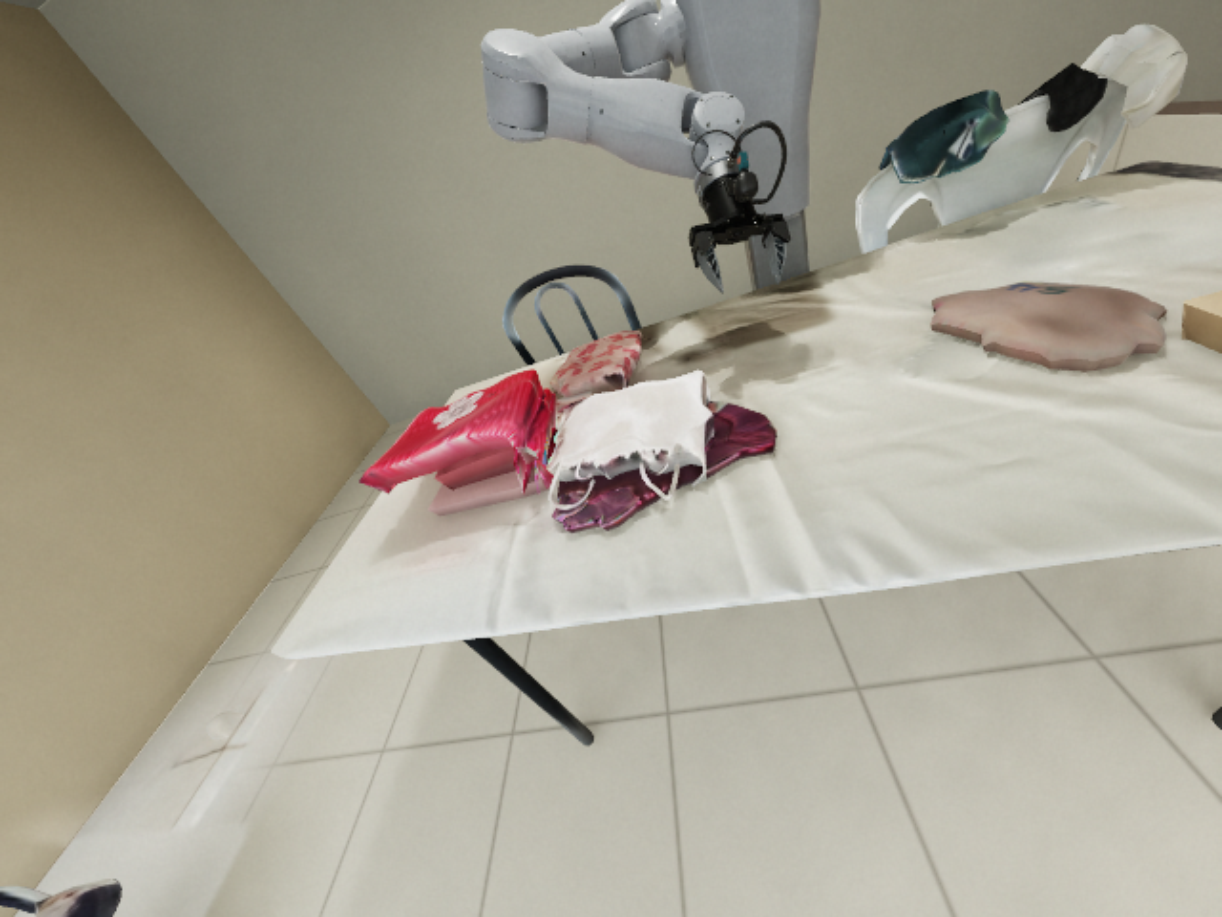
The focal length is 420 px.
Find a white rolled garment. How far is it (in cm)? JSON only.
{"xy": [1144, 71], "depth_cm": 66.4}
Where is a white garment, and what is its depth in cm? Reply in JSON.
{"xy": [621, 444], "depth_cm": 58.1}
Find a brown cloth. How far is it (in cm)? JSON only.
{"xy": [1060, 310], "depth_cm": 50.6}
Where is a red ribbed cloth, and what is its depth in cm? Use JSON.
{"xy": [505, 442], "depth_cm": 62.3}
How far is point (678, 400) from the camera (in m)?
0.605
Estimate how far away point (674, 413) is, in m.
0.585
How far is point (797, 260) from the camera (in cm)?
93.5
